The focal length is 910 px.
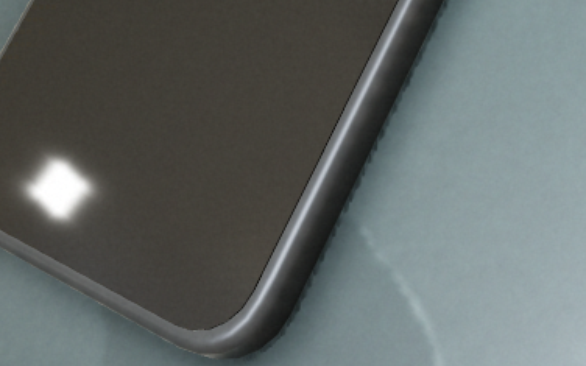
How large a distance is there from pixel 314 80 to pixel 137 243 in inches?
1.56

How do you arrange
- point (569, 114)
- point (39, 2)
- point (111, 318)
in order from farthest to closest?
point (39, 2), point (111, 318), point (569, 114)

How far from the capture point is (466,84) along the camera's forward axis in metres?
0.145

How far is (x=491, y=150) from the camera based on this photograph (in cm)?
13.9

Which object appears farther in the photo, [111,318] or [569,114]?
[111,318]

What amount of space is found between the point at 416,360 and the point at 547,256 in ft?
0.081

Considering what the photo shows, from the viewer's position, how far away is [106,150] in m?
0.163

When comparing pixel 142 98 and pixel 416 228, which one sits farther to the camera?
pixel 142 98

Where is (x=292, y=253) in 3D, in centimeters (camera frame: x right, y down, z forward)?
(0.0, 1.1, 14.0)

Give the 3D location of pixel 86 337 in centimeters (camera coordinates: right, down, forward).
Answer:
(-3.6, 2.7, 16.4)

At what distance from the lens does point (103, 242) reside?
6.16 inches

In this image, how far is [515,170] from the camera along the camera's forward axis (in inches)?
5.35

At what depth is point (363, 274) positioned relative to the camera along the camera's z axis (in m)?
0.142

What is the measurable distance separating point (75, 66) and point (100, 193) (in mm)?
28

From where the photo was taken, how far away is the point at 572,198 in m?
0.130

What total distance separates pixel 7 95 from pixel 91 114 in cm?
2.2

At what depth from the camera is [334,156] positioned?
0.141m
